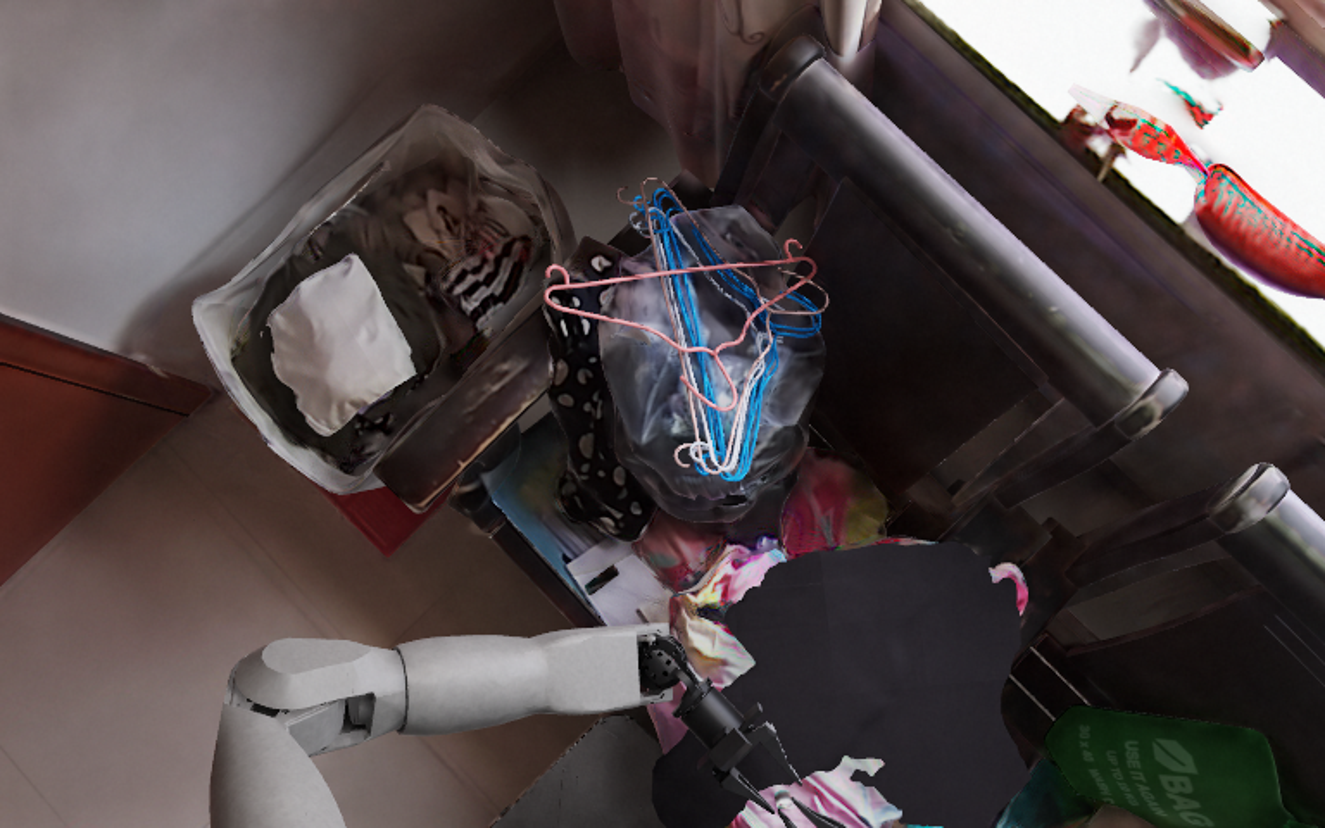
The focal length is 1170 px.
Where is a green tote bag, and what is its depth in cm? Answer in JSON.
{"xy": [1156, 754], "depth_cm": 161.6}
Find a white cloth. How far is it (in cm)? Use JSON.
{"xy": [333, 383], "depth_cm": 173.1}
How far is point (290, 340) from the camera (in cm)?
176.3
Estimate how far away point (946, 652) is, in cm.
149.2
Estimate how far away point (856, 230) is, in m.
1.466
